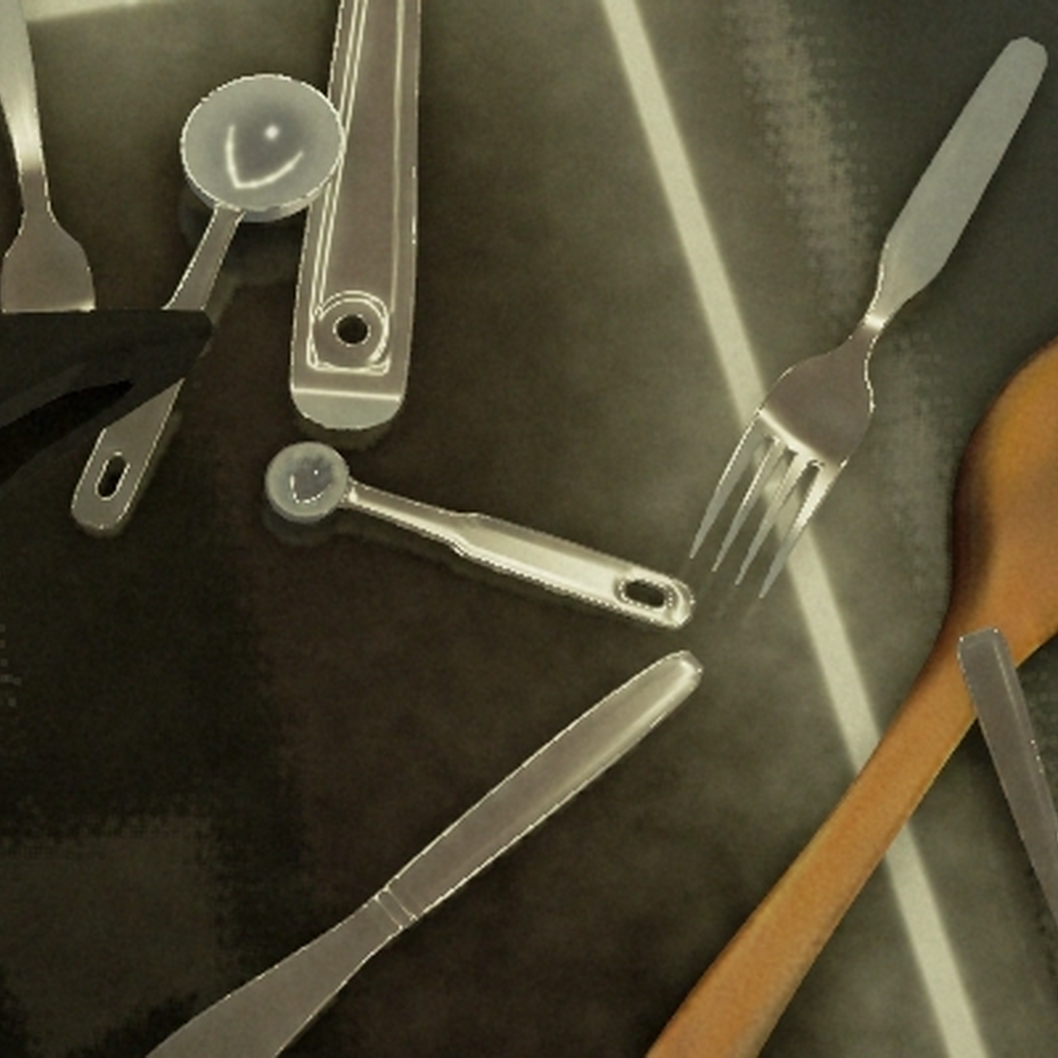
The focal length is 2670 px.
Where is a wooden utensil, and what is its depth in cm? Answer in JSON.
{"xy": [1024, 532], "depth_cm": 67.2}
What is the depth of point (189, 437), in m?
0.68
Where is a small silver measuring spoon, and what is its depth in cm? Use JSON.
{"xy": [548, 562], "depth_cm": 66.6}
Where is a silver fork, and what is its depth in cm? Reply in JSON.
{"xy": [829, 424], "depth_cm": 68.4}
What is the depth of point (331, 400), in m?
0.68
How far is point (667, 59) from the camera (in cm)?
72.8
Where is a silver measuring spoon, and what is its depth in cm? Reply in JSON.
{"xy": [247, 141], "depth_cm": 70.7}
